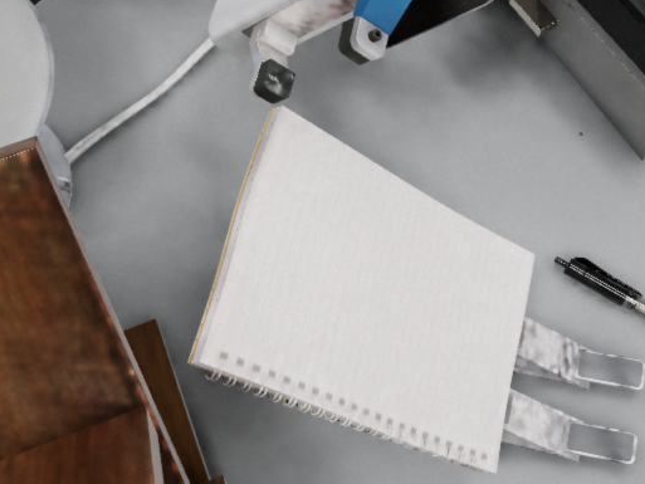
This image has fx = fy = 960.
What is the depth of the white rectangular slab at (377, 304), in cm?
51.5
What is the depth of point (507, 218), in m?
0.644
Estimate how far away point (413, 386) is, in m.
0.494
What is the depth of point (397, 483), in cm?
57.3
